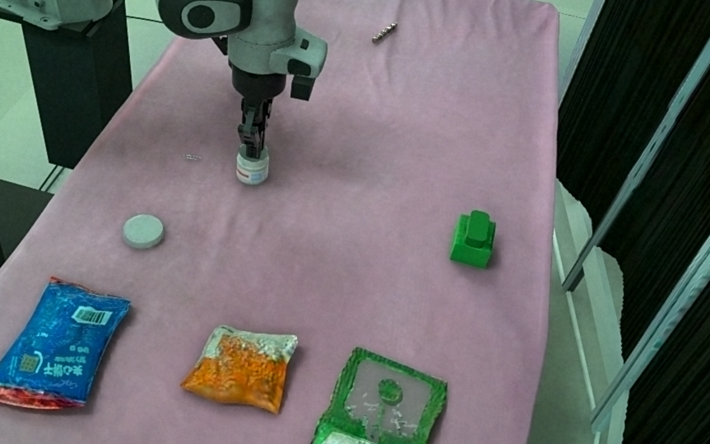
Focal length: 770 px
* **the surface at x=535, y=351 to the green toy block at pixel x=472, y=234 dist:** 18.0 cm
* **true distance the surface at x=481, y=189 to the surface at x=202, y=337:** 51.5 cm
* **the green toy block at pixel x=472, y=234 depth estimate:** 109.5 cm
